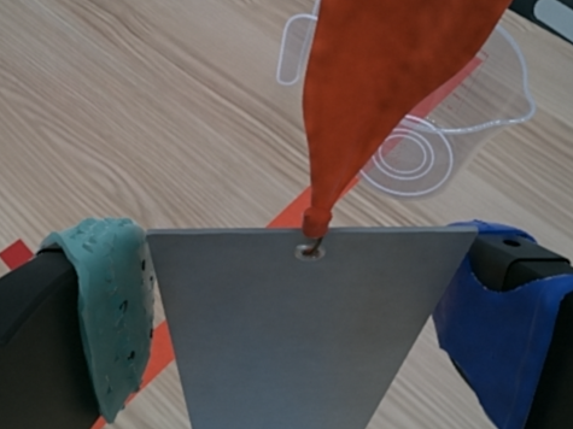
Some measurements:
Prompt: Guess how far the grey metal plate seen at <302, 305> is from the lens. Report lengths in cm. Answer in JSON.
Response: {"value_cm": 10.7}

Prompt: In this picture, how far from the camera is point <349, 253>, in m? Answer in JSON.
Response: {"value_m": 0.093}

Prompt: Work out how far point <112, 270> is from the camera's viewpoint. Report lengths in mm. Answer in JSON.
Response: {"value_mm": 90}

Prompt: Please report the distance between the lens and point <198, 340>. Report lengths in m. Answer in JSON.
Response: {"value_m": 0.118}

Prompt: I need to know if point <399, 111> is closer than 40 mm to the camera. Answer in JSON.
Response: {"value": false}

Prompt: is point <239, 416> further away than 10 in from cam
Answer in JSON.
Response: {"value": false}

